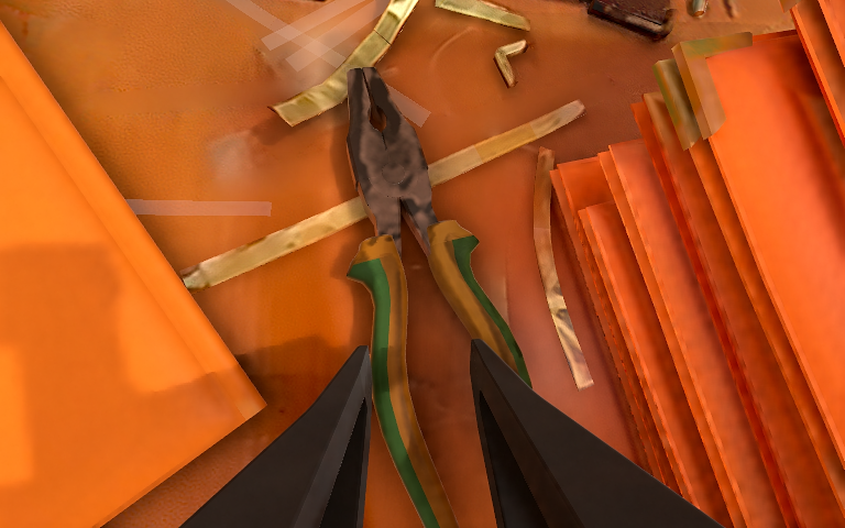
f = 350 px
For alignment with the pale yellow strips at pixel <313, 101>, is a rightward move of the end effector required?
Nope

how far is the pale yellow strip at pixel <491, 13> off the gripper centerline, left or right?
40 millimetres to the right

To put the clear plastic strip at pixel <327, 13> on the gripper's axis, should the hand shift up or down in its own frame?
Up

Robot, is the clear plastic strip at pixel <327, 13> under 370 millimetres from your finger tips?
Yep

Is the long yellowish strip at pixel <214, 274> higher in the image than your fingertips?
Yep

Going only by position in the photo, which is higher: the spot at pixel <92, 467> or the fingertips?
The fingertips

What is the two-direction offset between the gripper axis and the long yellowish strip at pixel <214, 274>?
71 millimetres to the left, 15 millimetres up

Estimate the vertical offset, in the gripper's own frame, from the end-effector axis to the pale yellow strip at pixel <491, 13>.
98 millimetres up

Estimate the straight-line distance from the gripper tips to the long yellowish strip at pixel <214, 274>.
Approximately 78 millimetres

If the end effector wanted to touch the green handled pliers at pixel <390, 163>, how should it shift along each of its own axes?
9 millimetres to the left, 46 millimetres up, 53 millimetres forward

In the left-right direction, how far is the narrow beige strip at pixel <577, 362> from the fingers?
66 millimetres to the right

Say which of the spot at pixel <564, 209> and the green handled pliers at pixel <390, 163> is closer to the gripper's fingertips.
The green handled pliers at pixel <390, 163>

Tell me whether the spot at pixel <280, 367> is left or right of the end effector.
Left

